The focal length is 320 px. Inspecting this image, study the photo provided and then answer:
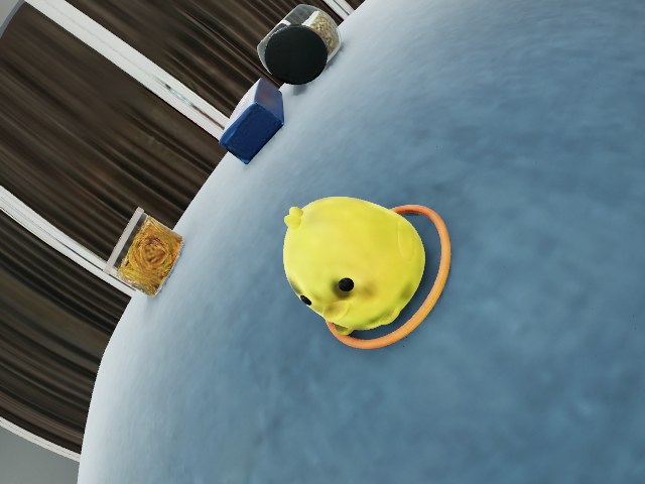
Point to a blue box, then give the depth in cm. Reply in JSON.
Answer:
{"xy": [252, 118], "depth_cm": 27.2}

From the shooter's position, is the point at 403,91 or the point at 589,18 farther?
the point at 403,91

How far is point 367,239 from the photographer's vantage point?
0.235ft

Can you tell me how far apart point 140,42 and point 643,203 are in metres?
0.83

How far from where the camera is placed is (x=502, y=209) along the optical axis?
0.07 meters

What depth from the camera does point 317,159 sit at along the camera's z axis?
0.17 metres

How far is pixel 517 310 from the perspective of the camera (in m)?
0.06

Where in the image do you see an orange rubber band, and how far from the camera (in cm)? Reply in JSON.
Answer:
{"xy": [427, 307], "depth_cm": 7.1}

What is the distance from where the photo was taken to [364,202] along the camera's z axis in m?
0.08

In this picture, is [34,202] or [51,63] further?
[34,202]

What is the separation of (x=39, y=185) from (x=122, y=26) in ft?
1.45

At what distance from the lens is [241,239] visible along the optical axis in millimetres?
196

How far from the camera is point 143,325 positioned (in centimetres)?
30.3

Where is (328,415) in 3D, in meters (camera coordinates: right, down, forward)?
(0.001, 0.046, 0.076)

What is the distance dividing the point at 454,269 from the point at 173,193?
2.512ft

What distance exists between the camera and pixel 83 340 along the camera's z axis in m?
0.64

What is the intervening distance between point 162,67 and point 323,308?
0.75 m

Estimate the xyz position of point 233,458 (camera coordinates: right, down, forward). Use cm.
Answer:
(-3.1, 7.5, 9.1)

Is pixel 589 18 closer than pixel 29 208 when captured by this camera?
Yes

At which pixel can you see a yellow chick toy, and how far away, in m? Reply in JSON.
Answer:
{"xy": [358, 249], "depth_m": 0.071}
